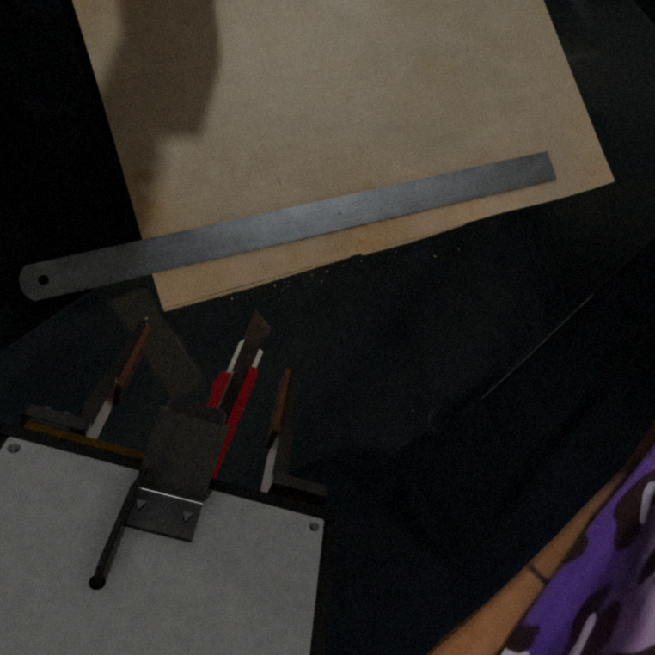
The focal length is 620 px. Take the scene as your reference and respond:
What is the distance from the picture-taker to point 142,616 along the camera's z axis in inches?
8.53

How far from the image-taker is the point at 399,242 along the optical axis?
510 mm

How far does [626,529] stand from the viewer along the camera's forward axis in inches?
17.92

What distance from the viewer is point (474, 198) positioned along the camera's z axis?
52.9 cm

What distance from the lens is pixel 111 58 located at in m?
0.49

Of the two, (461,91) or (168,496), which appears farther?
(461,91)

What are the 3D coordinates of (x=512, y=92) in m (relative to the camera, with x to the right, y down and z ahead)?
(0.166, -0.211, 0.548)

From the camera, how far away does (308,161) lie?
50.5cm

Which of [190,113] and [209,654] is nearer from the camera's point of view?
[209,654]

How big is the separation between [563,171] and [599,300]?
4.73 inches

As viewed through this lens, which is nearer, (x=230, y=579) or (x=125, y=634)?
(x=125, y=634)

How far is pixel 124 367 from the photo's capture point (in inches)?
12.25

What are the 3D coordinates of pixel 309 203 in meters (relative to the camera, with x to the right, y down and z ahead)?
(-0.014, -0.099, 0.499)

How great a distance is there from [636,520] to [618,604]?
0.07 meters

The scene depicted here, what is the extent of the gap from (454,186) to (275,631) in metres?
0.40

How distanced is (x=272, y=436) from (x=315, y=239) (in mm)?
221

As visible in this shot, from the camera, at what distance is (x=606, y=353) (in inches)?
20.89

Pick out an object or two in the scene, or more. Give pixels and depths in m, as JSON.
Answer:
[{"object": "silver metal ruler", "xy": [334, 219], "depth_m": 0.501}, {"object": "light plywood board", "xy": [326, 25], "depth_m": 0.524}]
